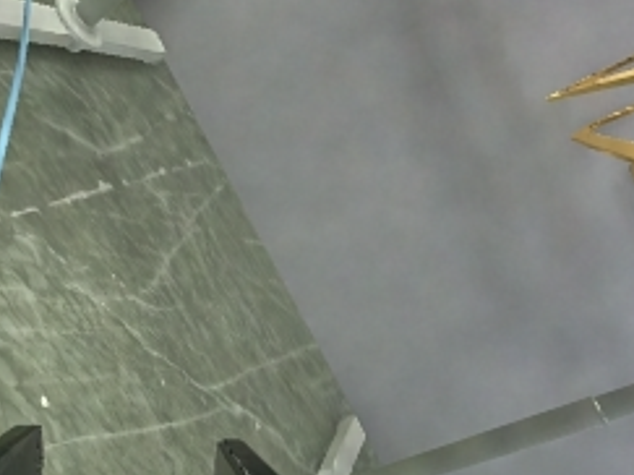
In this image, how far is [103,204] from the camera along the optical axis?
49.0cm

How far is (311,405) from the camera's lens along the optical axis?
27.58 inches

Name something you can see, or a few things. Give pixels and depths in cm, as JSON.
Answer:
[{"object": "clothes rack", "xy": [457, 458], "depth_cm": 54.1}]

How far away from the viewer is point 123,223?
19.97 inches

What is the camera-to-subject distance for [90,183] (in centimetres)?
48.6

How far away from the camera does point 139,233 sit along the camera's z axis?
0.523 meters

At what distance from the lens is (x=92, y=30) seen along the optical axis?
1.799ft

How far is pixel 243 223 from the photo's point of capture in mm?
763
